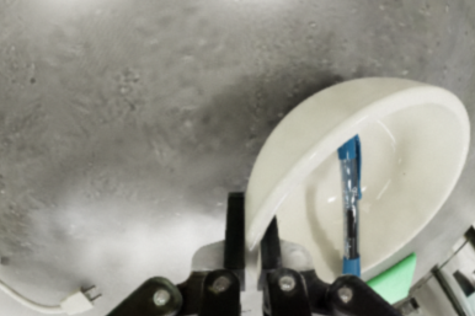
forward gripper travel left to the blue pen @ 350,172: 17mm
sideways alignment to the blue pen @ 350,172: 54mm to the right
